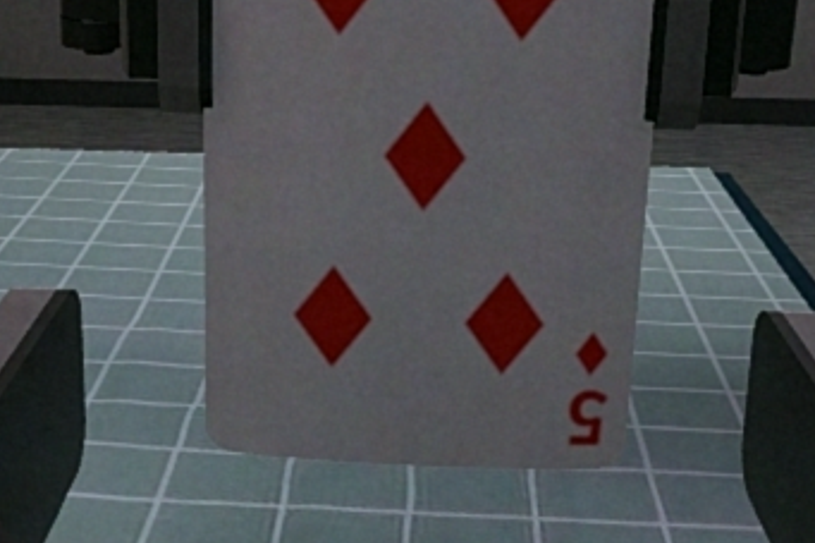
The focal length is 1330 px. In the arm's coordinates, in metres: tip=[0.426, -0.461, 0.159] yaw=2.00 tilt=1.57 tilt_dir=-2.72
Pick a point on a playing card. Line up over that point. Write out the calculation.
Playing card: at (440, 238)
Spot straight below the gripper: below the image
Error right in the image ≈ 0.003 m
Error up in the image ≈ 0.019 m
Image right, in the arm's axes = (cos(yaw), sin(yaw)) = (cos(2.00), sin(2.00)) = (-0.416, 0.909)
Image up, in the arm's axes = (-sin(yaw), cos(yaw)) = (-0.909, -0.416)
Move = error right × image right + error up × image up = 0.003 × (-0.416, 0.909) + 0.019 × (-0.909, -0.416) = (-0.019, -0.005) m
New position = tip + move = (0.426, -0.461) + (-0.019, -0.005) = (0.407, -0.466) m
Length of the move = √((-0.019)² + (-0.005)²) = 0.01965 m
Lined up before the move (within 0.02 m)? 0.01965 < 0.02, so yes
